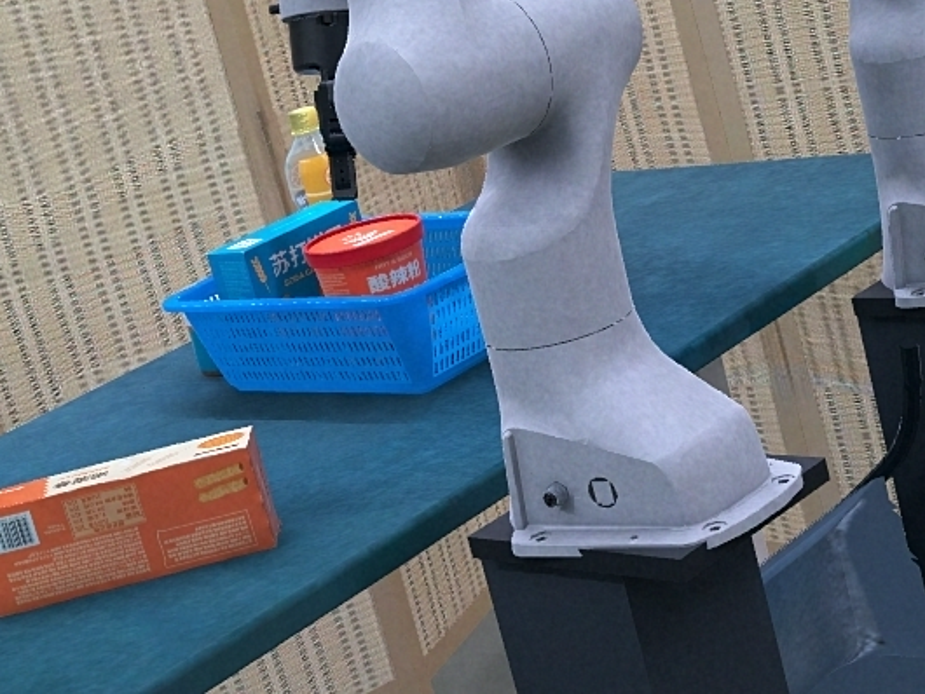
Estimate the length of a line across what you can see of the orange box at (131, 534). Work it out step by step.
Actual size ≈ 9.8 cm
Edges: (112, 460), (143, 580)
Size in the image = √((143 - 112)² + (580 - 460)²) = 124 px
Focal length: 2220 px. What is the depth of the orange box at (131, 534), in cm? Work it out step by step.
Distance from the camera = focal length · actual size / size in the image = 2220 · 9.8 / 124 = 175.5 cm
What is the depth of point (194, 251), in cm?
293.0
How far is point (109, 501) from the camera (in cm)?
171.4
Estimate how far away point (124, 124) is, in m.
2.86
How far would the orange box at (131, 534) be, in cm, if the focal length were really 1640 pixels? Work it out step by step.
Distance from the camera = focal length · actual size / size in the image = 1640 · 9.8 / 124 = 129.6 cm
